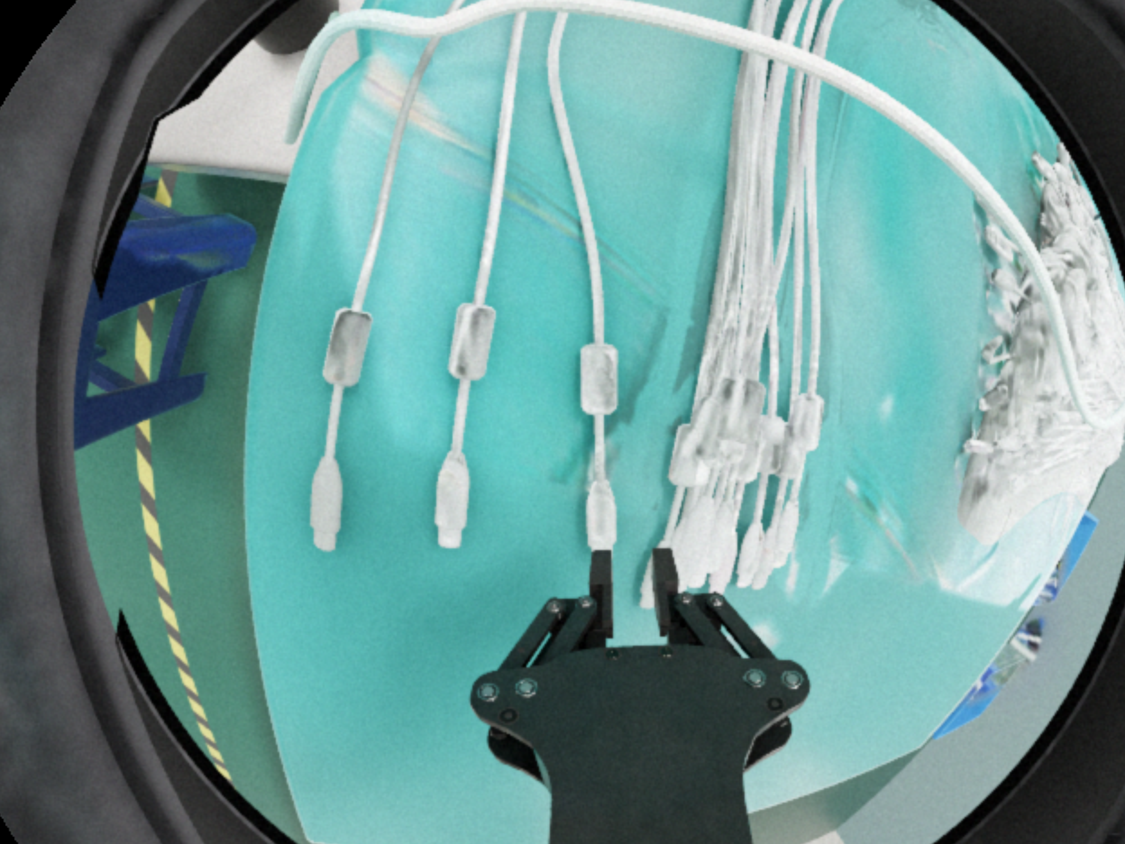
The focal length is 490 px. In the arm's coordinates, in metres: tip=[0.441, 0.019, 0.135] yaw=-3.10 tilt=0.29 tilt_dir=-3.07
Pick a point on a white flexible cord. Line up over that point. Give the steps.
White flexible cord: pixel (832, 78)
Where the gripper would land: (578, 467)
Offset right in the picture ~ 0.083 m
Offset up in the picture ~ 0.188 m
Picture right, in the arm's axes = (cos(yaw), sin(yaw)) = (cos(-3.10), sin(-3.10)) = (-0.999, -0.042)
Picture up, in the arm's axes = (-sin(yaw), cos(yaw)) = (0.042, -0.999)
Move = offset right * picture right + offset up * picture up = 0.083 * (-0.999, -0.042) + 0.188 * (0.042, -0.999) = (-0.075, -0.191) m
New position = tip + move = (0.441, 0.019) + (-0.075, -0.191) = (0.366, -0.172) m
Distance to move = sqrt((-0.075)**2 + (-0.191)**2) = 0.205 m
Already lined up (within 0.02 m)? 0.205 >= 0.02, so no
